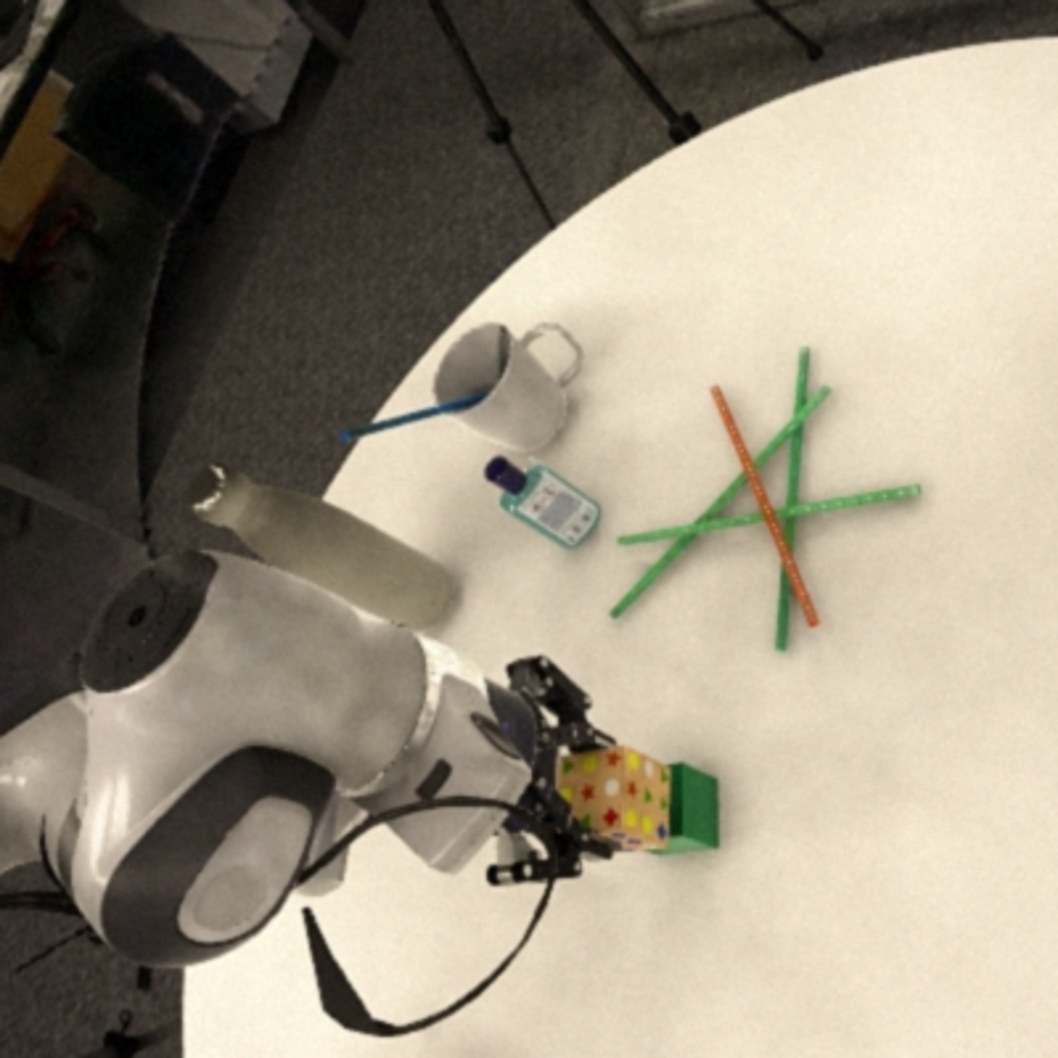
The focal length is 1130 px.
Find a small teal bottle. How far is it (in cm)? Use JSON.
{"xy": [546, 493], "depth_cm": 91.5}
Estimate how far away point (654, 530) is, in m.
0.930
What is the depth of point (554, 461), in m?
1.030
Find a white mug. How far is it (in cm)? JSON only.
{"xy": [538, 408], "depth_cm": 100.0}
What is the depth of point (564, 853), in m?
0.672
